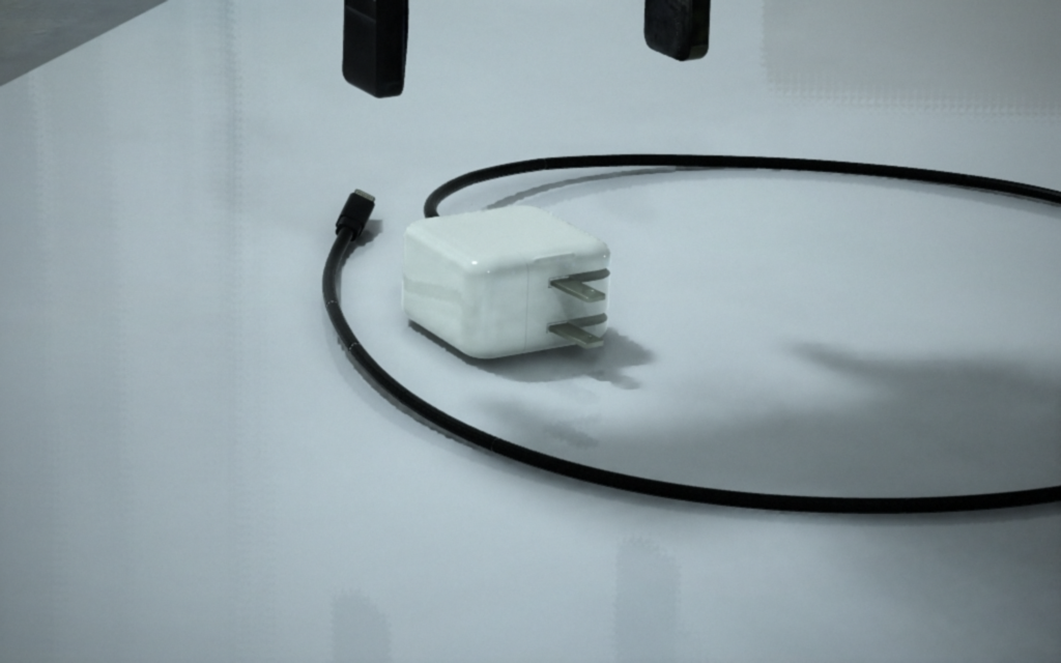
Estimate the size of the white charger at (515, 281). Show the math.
Physical span ≈ 5.7 cm
Edge pixels: (402, 281), (610, 281)
Span in the image = 610 − 402 = 208 px
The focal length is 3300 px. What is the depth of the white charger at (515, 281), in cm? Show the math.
Depth = focal length × physical span ÷ span in the image = 3300 × 5.7 ÷ 208 = 90.4 cm
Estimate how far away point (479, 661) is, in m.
0.70
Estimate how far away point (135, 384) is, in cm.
84.8
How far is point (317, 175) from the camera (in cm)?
102.4
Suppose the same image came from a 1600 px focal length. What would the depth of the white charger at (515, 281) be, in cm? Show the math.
Depth = focal length × physical span ÷ span in the image = 1600 × 5.7 ÷ 208 = 43.8 cm
